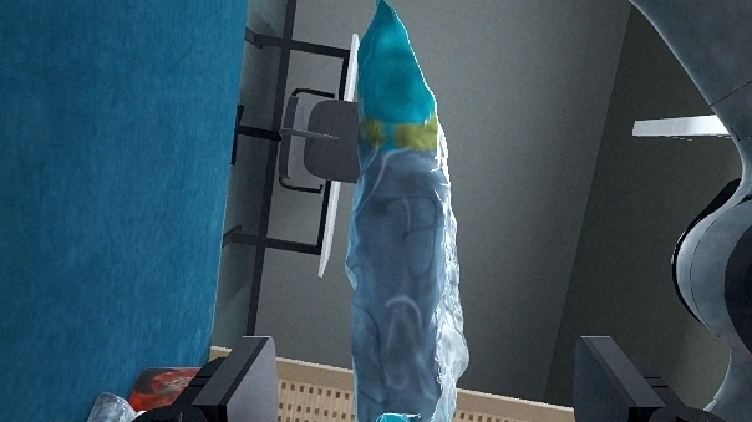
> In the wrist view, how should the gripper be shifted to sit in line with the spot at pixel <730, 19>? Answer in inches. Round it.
Right by 7in, up by 4in
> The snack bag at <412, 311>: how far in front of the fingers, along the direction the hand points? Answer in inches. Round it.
3in
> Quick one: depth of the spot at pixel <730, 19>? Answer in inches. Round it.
15in
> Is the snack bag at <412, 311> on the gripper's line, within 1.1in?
Yes
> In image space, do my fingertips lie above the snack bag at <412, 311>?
No
